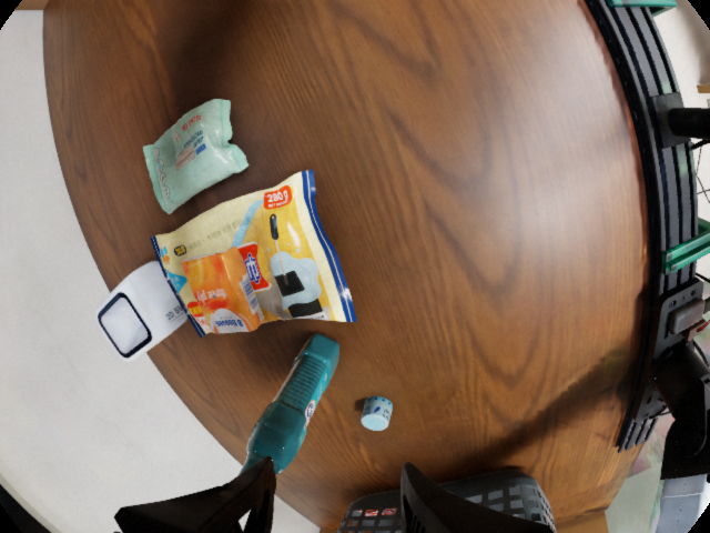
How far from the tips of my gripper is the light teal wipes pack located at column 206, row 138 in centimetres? 25.4 cm
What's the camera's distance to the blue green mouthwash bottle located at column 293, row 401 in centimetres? 21.5 cm
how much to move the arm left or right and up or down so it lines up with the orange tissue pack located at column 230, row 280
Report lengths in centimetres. Left 9.2 cm; up 7.7 cm
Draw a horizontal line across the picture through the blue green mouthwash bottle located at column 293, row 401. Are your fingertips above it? No
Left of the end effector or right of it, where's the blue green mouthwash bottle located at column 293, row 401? Left
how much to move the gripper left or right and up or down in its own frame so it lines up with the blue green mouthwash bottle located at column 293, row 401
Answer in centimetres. Left 4.3 cm; down 2.1 cm
